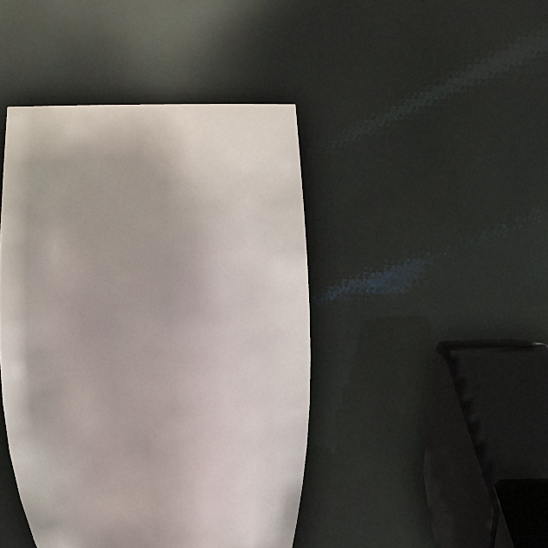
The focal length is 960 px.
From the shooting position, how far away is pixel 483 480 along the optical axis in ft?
0.21

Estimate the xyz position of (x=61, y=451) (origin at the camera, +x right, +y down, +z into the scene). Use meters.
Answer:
(-0.021, 0.017, 0.092)

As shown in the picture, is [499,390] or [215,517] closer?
[499,390]

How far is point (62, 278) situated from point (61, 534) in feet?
0.08

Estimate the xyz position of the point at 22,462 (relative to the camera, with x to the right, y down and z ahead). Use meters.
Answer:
(-0.024, 0.018, 0.092)

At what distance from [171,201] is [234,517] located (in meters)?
0.03

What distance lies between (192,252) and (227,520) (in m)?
0.03

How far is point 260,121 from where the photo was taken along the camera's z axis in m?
0.09

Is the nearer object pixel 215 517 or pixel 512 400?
pixel 512 400

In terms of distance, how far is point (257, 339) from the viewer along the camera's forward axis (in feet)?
0.30

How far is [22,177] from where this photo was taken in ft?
0.30

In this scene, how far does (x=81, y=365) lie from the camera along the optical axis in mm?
91

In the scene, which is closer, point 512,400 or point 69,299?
point 512,400

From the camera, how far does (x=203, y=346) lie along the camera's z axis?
92 millimetres

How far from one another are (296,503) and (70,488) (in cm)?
2.2

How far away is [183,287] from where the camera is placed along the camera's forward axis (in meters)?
0.09

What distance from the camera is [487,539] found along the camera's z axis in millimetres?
63

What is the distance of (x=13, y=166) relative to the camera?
90 mm

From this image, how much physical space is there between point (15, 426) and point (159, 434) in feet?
0.05

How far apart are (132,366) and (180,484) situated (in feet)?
0.04

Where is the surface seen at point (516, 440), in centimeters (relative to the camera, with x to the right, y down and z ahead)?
(1.6, 1.1, 6.5)
